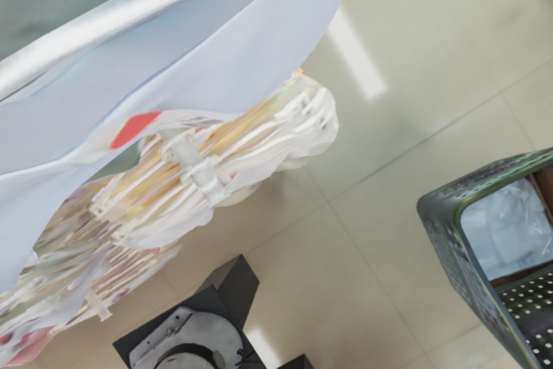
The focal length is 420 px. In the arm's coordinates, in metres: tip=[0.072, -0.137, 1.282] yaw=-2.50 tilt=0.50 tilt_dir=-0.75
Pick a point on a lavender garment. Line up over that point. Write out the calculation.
Lavender garment: pixel (179, 46)
Where the gripper would land: (297, 177)
Offset right in the image: about -0.030 m
Offset up in the image: about 0.091 m
Image right, in the arm's axes = (cos(yaw), sin(yaw)) = (cos(-2.50), sin(-2.50)) = (-0.801, -0.598)
Image up, in the arm's axes = (-sin(yaw), cos(yaw)) = (0.598, -0.801)
Move = offset right * image right + offset up * image up = -0.030 * (-0.801, -0.598) + 0.091 * (0.598, -0.801) = (0.078, -0.055) m
Target = tip + move = (0.072, -0.137) + (0.078, -0.055) = (0.150, -0.192) m
Length of the move = sqrt(0.078^2 + (-0.055)^2) = 0.095 m
Lined up already (within 0.02 m)? 0.095 >= 0.02, so no
